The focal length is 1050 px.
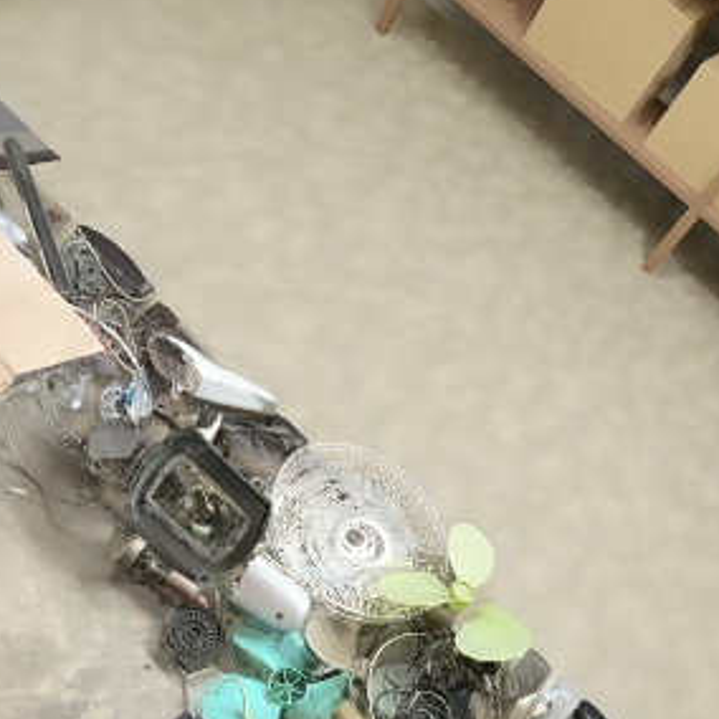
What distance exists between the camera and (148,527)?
2.007 meters

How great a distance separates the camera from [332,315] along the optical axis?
9.073 ft

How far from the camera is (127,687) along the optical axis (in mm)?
1855

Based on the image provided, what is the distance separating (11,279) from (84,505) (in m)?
0.480

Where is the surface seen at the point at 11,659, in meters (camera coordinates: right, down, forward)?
(-0.618, 0.531, 1.806)

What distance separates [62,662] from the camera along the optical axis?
6.034 feet

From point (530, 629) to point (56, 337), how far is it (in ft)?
4.059

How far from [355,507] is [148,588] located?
527 mm

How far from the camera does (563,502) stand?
2.653 meters

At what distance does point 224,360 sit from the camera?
2501 millimetres

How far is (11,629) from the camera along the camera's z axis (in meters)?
1.844

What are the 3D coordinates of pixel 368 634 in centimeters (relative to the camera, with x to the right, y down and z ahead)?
(1.8, 56.1, 208.8)

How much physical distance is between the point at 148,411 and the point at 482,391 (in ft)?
3.211

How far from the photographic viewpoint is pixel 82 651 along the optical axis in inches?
73.53
